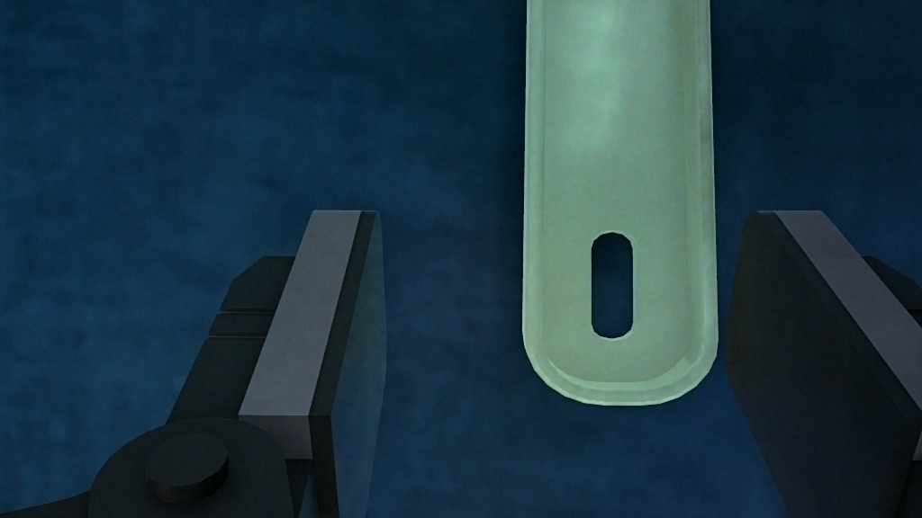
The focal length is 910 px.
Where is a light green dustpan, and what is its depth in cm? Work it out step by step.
Location: (630, 160)
Opposite edges: (524, 202), (714, 202)
Size in the image = 714 − 524 = 190 px
Physical size ≈ 2.3 cm
Depth = focal length × physical size ÷ size in the image = 910 × 2.3 ÷ 190 = 11.0 cm
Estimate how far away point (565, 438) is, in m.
0.143
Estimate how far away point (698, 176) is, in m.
0.112
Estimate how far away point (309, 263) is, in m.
0.084
